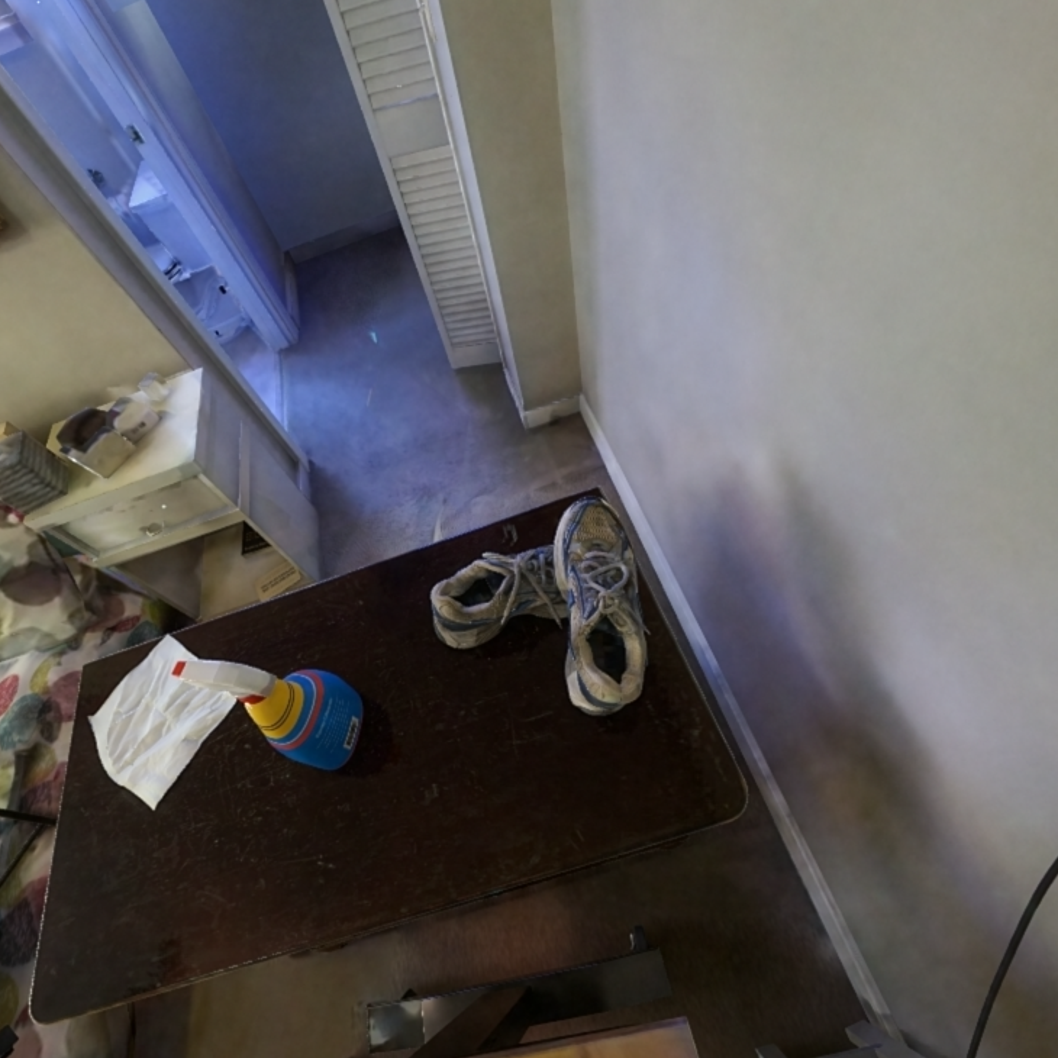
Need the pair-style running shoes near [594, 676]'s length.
26.6 cm
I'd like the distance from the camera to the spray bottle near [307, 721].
63.6 cm
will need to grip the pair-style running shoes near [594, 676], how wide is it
8.7 cm
